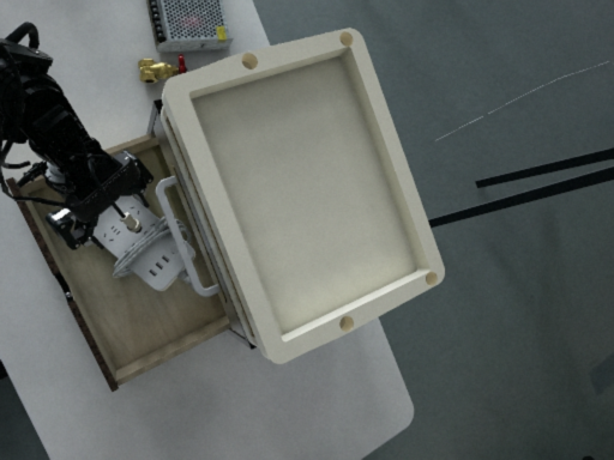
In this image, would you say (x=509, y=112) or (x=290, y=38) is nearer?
(x=290, y=38)

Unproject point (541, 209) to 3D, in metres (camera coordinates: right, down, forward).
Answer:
(1.097, -0.098, 2.141)

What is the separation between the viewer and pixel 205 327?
763 millimetres

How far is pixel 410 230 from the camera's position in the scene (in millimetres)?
619

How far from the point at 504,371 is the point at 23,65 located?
6.810 feet

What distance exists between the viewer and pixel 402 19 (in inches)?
74.88

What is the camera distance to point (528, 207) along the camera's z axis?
2110 mm

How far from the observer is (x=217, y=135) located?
0.542 metres

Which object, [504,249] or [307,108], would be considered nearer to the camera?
[307,108]

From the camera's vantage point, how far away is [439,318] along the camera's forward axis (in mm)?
1885

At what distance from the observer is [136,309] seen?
73.7cm

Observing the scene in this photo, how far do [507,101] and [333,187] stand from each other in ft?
5.991

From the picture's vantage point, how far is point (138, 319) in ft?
2.419

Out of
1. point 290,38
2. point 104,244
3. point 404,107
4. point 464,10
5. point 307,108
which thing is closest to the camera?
point 307,108

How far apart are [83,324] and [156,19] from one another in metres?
0.512

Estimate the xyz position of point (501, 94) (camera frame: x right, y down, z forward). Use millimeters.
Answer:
(890, -621, 2089)

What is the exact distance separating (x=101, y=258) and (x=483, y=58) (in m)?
1.929
